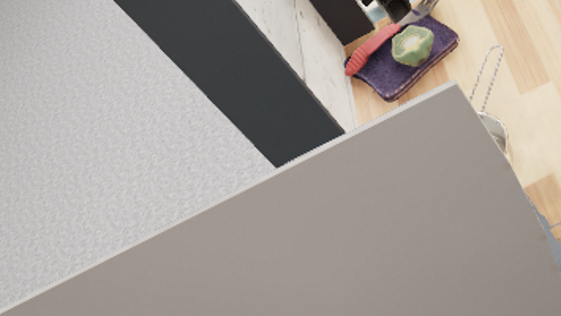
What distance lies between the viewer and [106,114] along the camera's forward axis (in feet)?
7.529

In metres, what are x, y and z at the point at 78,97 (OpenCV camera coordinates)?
(-0.594, -0.179, 2.453)

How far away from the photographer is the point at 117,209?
6.532 feet

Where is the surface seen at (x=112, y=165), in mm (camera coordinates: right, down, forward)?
(-426, 18, 2121)

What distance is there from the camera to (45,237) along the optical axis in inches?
82.62

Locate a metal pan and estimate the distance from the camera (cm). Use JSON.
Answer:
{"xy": [501, 139], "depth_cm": 76.7}

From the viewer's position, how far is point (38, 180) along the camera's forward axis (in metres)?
2.289

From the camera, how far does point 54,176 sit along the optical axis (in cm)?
225.6

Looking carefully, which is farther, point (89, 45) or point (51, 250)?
point (89, 45)

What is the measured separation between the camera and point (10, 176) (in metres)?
2.400

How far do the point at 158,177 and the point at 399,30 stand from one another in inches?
45.09

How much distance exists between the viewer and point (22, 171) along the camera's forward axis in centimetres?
237.4

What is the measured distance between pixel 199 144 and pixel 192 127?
0.261 ft

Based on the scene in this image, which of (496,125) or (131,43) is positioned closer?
(496,125)

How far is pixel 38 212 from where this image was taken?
7.183ft

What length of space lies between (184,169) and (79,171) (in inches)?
15.82

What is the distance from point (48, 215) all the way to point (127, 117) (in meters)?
0.327

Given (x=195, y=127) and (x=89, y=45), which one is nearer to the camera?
(x=195, y=127)
